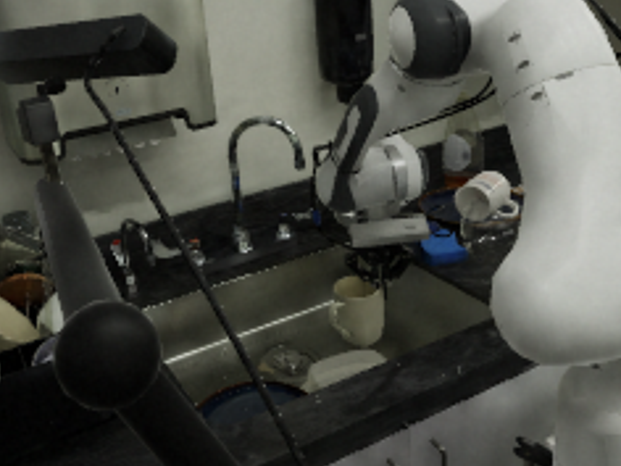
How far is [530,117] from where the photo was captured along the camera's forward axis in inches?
25.65

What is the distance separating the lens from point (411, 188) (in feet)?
3.658

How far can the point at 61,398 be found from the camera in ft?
2.738

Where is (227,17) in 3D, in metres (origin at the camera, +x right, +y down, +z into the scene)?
(-0.162, -0.420, 1.289)

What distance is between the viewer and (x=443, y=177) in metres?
1.714

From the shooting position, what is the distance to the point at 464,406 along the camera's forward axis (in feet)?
3.456

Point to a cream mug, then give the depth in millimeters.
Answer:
[369,317], 1307 millimeters

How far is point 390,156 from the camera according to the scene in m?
1.104

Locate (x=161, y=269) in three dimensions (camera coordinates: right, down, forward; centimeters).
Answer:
(-30.4, 7.4, 137.1)

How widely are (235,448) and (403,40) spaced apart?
54.5cm

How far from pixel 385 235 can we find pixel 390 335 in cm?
28.4

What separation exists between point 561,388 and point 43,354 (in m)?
0.587

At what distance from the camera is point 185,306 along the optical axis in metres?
1.296

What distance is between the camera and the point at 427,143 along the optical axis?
1.667 meters

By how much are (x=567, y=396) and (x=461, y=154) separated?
38.89 inches
